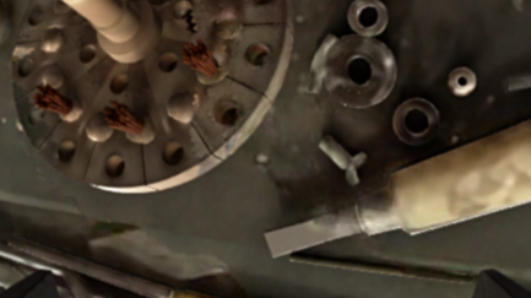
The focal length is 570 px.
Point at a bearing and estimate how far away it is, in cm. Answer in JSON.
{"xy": [342, 53], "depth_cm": 23.3}
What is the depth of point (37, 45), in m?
0.253
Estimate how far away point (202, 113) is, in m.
0.220
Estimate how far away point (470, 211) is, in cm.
20.9
